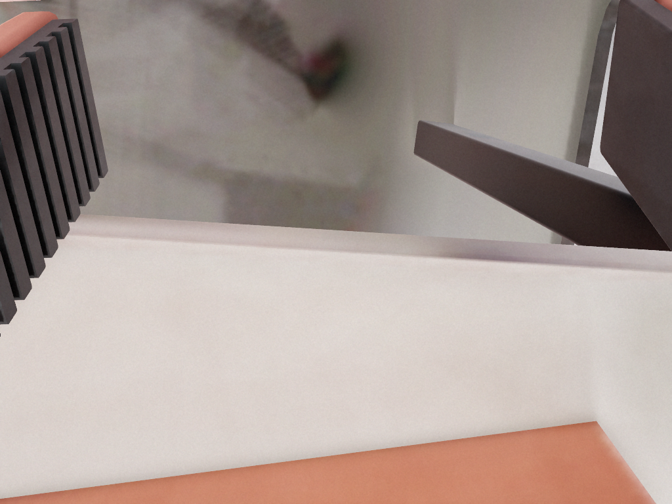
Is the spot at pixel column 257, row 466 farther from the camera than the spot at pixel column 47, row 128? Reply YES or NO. YES
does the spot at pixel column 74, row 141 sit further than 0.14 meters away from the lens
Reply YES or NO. NO
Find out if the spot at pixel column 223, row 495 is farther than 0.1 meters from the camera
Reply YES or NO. YES
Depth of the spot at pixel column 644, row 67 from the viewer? around 0.09 meters
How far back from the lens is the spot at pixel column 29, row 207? around 0.08 meters
